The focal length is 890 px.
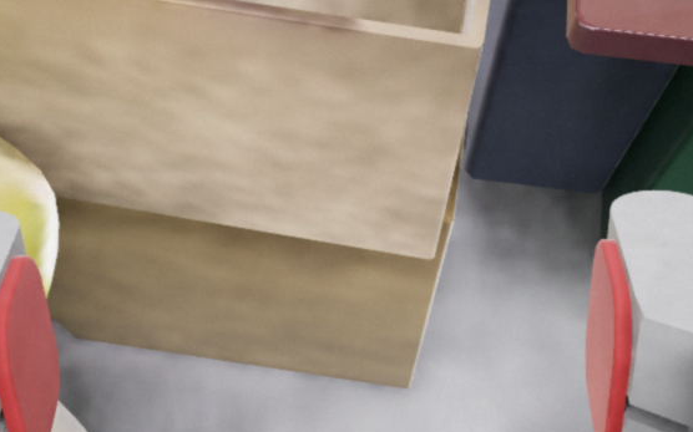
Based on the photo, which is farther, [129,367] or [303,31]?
[129,367]

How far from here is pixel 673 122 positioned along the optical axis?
0.815 meters

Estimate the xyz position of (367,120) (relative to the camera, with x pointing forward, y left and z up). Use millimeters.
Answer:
(382, -9, 41)

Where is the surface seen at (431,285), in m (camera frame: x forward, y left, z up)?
(0.649, -0.063, -0.051)

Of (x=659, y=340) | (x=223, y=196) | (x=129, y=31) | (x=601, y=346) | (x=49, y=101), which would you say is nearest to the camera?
(x=659, y=340)

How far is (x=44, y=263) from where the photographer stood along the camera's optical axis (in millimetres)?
449

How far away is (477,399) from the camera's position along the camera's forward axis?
3.249 ft

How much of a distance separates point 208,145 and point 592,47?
0.230 m

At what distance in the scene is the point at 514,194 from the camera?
108.6 centimetres

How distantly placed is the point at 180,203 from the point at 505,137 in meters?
0.540

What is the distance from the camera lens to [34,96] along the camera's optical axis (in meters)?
0.421

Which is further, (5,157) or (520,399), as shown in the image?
(520,399)

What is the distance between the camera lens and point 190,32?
0.344 meters

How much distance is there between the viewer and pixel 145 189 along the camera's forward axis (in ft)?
1.661

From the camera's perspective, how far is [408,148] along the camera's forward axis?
1.310 feet

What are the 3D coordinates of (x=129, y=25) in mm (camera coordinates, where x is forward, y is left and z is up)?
(348, 85, 74)

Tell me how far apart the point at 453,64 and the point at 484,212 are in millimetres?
760

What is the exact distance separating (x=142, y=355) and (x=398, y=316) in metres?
0.399

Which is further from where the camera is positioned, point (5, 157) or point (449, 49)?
point (5, 157)

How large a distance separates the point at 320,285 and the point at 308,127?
30.7 centimetres

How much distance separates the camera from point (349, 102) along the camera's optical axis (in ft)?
1.217

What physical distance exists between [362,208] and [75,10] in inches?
7.34

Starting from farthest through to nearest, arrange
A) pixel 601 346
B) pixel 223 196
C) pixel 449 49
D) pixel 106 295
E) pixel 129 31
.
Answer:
pixel 106 295 > pixel 223 196 > pixel 129 31 > pixel 449 49 > pixel 601 346
